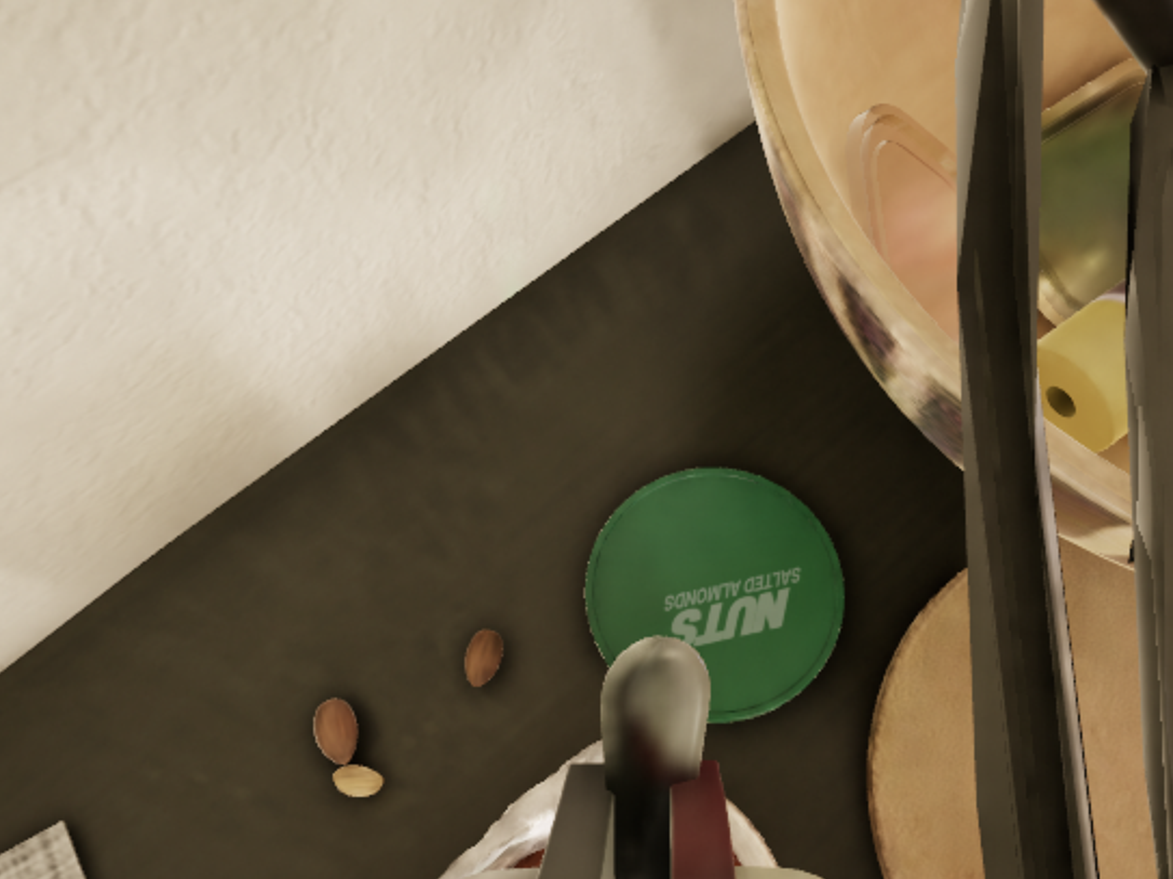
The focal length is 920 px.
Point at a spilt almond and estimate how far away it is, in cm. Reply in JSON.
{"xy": [338, 728], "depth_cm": 29.2}
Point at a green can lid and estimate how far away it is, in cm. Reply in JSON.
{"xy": [772, 584], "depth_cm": 31.3}
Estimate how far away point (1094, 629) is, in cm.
30.8
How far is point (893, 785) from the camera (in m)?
0.29
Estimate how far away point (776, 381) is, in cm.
34.5
